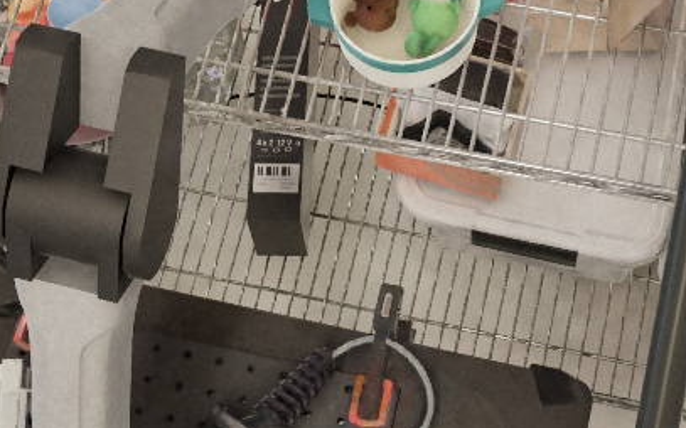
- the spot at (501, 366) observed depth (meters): 1.3
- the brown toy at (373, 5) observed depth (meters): 1.4
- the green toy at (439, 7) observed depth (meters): 1.4
